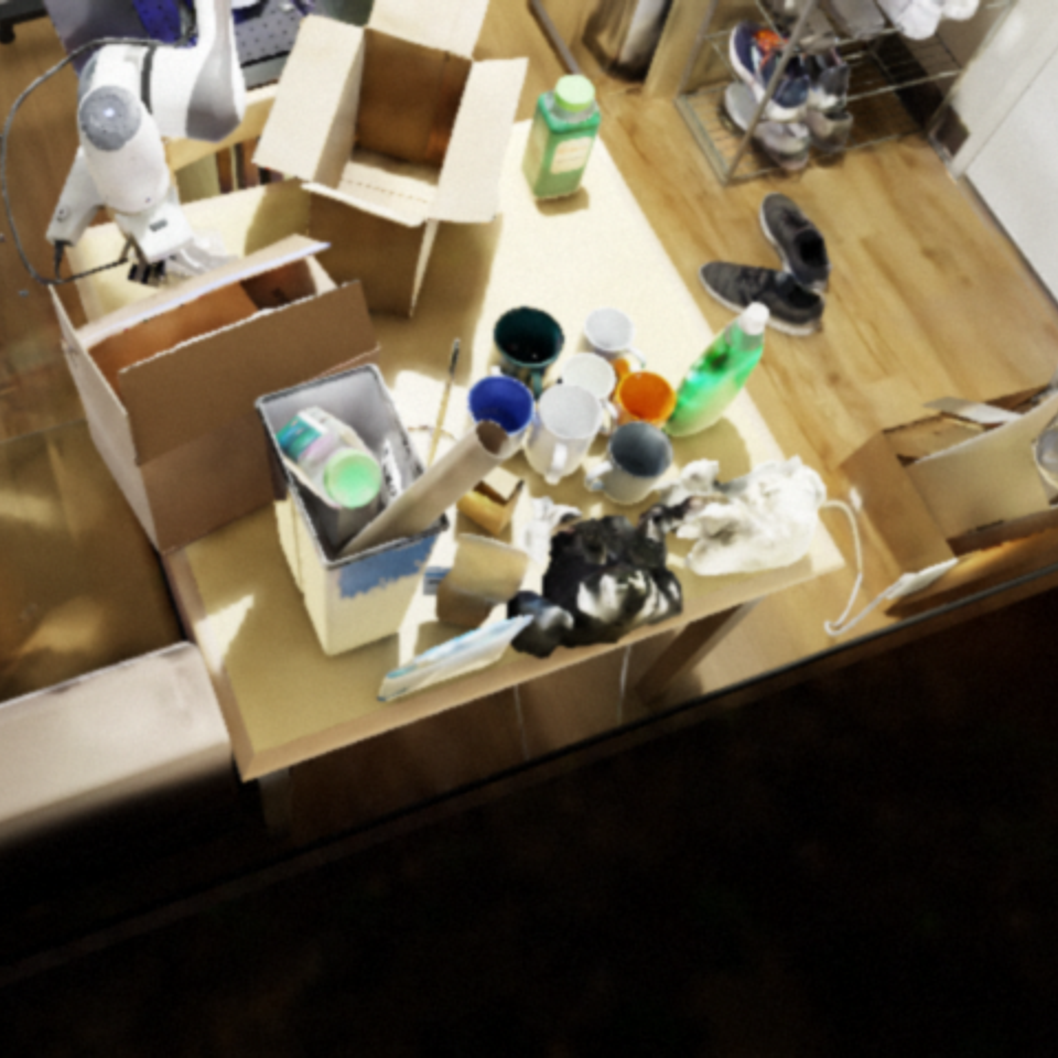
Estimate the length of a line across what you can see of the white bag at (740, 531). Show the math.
Physical size ≈ 12.7 cm
Edges: (737, 478), (743, 570)
Apparent size = √((743 - 737)² + (570 - 478)²) = 92 px
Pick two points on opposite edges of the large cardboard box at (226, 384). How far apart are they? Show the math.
Physical size ≈ 39.4 cm
Edges: (88, 426), (376, 340)
Apparent size = √((376 - 88)² + (426 - 340)²) = 301 px
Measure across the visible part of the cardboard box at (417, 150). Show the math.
Physical size ≈ 33.6 cm
Edges: (273, 100), (499, 179)
Apparent size = √((499 - 273)² + (179 - 100)²) = 239 px
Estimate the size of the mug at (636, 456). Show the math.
Physical size ≈ 11.9 cm
Edges: (610, 500), (654, 427)
Apparent size = √((654 - 610)² + (500 - 427)²) = 85 px
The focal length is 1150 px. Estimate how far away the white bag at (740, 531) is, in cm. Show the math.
Depth = focal length × physical size / apparent size = 1150 × 12.7 / 92 = 158.8 cm
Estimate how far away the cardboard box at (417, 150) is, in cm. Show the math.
Depth = focal length × physical size / apparent size = 1150 × 33.6 / 239 = 161.7 cm
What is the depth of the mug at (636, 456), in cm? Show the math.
Depth = focal length × physical size / apparent size = 1150 × 11.9 / 85 = 161.0 cm
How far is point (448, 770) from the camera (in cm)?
225.8
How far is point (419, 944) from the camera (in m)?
2.145
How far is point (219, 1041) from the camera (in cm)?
205.2
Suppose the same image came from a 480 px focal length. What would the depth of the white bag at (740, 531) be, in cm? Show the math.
Depth = focal length × physical size / apparent size = 480 × 12.7 / 92 = 66.3 cm
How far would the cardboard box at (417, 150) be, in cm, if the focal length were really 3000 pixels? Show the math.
Depth = focal length × physical size / apparent size = 3000 × 33.6 / 239 = 421.8 cm
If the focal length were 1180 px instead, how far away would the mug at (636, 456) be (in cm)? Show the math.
Depth = focal length × physical size / apparent size = 1180 × 11.9 / 85 = 165.2 cm
